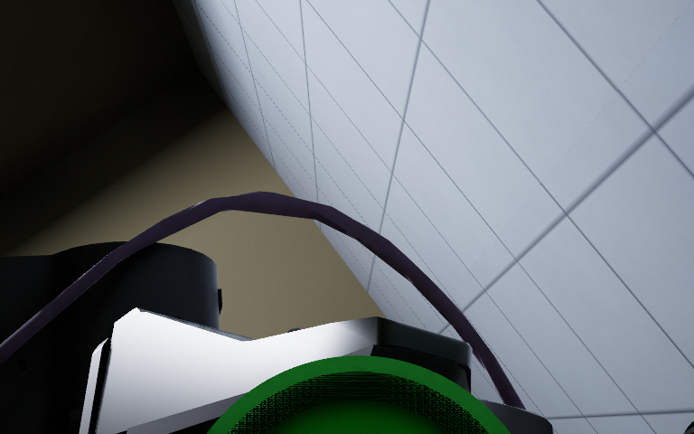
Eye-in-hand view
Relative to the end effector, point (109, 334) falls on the left.
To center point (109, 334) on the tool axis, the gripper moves 0.06m left and 0.08m down.
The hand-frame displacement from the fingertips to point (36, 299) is 0.08m left, 0.07m down and 0.14m forward.
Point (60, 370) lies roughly 0.17m from the fingertips.
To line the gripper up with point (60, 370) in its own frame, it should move 0.07m left and 0.08m down.
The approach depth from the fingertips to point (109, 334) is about 0.13m.
